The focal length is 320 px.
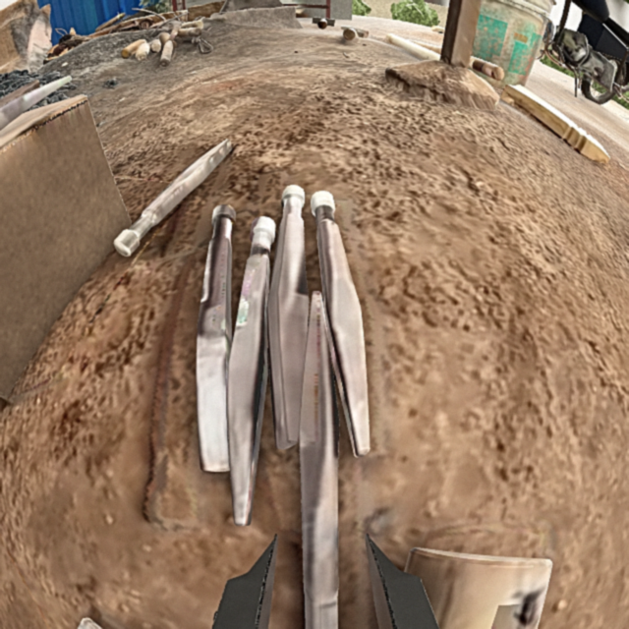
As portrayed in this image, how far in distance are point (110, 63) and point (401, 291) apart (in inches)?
44.95

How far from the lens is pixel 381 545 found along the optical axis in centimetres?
12.7

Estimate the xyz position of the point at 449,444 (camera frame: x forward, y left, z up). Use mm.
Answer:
(158, -74, -72)

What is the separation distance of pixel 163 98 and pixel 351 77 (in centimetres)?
38.1

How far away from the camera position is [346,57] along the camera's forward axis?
2.093 feet

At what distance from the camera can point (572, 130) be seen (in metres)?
0.453

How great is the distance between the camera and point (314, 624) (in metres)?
0.093

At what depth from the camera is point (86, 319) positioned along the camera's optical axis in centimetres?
20.8

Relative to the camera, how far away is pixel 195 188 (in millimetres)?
303

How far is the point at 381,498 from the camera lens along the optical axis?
142mm

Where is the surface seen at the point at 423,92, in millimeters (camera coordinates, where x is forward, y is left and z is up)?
(418, -176, 358)

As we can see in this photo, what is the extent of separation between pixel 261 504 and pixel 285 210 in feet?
0.695

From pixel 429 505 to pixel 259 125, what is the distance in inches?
18.19

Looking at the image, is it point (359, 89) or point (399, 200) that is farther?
point (359, 89)

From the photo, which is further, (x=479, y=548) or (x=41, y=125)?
(x=41, y=125)

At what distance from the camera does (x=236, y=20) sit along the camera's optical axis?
84.2cm

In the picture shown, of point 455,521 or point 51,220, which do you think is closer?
point 455,521
